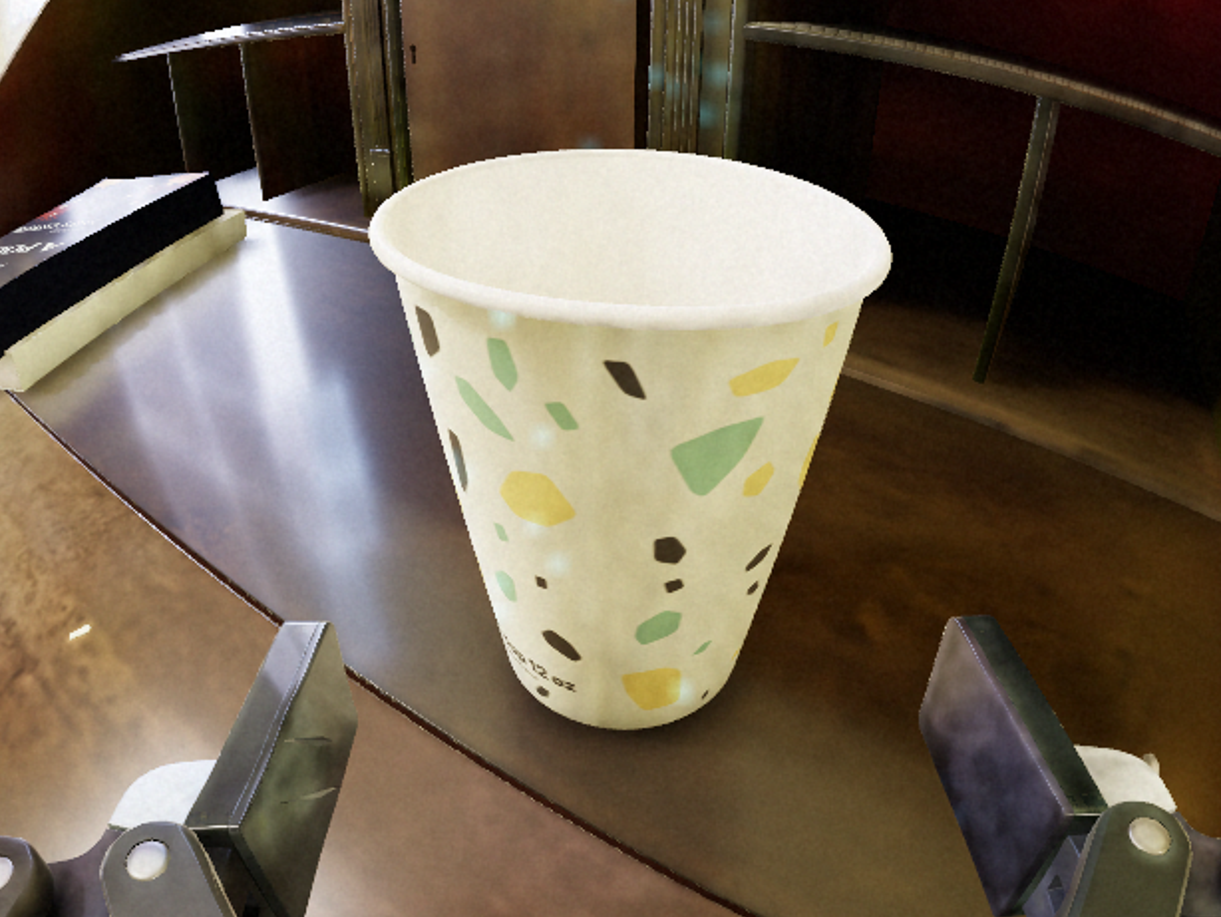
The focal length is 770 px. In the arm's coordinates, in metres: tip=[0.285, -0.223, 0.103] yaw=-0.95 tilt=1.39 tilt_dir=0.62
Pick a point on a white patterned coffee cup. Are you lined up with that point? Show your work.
White patterned coffee cup: at (651, 516)
Where the gripper would land if lowered vertically: (626, 816)
Offset right in the picture ≈ 0.001 m
Offset up in the picture ≈ 0.014 m
Picture right, in the arm's axes = (cos(yaw), sin(yaw)) = (cos(-0.95), sin(-0.95)) = (0.582, -0.813)
Picture up, in the arm's axes = (-sin(yaw), cos(yaw)) = (0.813, 0.582)
Move = offset right × picture right + offset up × picture up = 0.001 × (0.582, -0.813) + 0.014 × (0.813, 0.582) = (0.012, 0.007) m
New position = tip + move = (0.285, -0.223) + (0.012, 0.007) = (0.297, -0.216) m
Length of the move = √(0.012² + 0.007²) = 0.014 m
Lined up (within 0.02 m)? 0.014 < 0.02, so yes
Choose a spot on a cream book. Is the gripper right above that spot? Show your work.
Cream book: at (175, 261)
Where the gripper would land if lowered vertically: (626, 816)
Offset right in the picture ≈ -0.255 m
Offset up in the picture ≈ 0.314 m
Picture right, in the arm's axes = (cos(yaw), sin(yaw)) = (cos(-0.95), sin(-0.95)) = (0.582, -0.813)
Picture up, in the arm's axes = (-sin(yaw), cos(yaw)) = (0.813, 0.582)
Move = offset right × picture right + offset up × picture up = -0.255 × (0.582, -0.813) + 0.314 × (0.813, 0.582) = (0.107, 0.390) m
New position = tip + move = (0.285, -0.223) + (0.107, 0.390) = (0.392, 0.167) m
Length of the move = √(0.107² + 0.390²) = 0.404 m
Lined up (within 0.02 m)? 0.404 ≥ 0.02, so no
